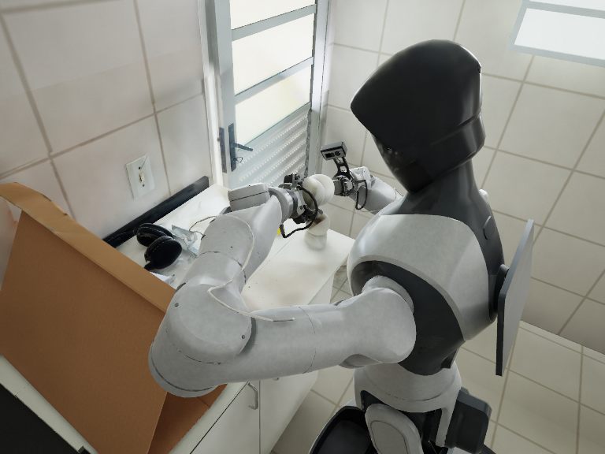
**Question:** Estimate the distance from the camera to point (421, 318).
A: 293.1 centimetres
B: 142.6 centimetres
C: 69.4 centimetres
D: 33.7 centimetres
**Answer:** C

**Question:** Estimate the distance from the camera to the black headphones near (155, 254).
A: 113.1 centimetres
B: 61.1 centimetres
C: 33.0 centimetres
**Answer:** A

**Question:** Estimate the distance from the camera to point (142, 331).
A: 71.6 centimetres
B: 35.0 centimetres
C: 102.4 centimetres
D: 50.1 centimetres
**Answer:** A

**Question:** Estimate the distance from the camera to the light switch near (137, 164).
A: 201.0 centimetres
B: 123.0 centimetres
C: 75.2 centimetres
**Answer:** B

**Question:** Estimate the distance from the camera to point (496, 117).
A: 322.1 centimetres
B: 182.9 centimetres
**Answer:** B

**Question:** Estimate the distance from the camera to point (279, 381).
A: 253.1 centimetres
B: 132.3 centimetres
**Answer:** B

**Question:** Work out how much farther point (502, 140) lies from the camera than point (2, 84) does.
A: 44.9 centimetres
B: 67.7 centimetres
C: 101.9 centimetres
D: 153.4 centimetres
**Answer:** C

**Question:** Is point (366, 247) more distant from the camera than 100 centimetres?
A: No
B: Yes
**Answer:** A

